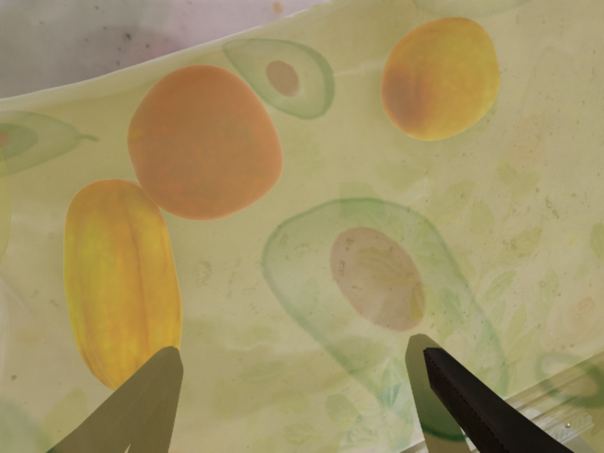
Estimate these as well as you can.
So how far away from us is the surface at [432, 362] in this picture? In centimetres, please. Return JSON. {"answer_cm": 8.1}
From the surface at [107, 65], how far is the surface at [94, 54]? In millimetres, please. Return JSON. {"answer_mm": 7}
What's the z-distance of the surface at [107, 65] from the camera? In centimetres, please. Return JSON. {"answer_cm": 15.8}
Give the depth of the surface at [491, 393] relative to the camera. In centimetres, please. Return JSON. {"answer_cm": 6.8}
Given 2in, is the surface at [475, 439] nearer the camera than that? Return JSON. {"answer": false}
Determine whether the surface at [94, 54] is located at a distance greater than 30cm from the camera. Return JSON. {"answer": false}
